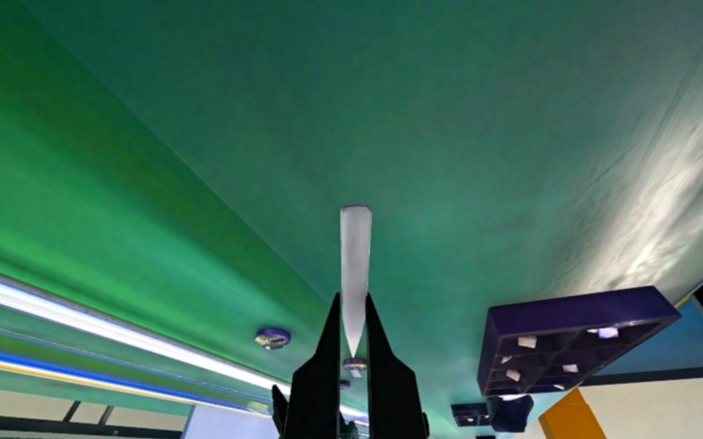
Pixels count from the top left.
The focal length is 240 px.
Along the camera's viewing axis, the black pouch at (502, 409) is 60 cm out.
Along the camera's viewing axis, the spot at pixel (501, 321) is 24 cm out.
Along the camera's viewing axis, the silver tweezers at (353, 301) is 10 cm out.
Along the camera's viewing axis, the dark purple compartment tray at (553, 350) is 27 cm out.
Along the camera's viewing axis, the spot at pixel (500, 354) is 28 cm out.
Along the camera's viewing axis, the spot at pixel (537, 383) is 40 cm out.
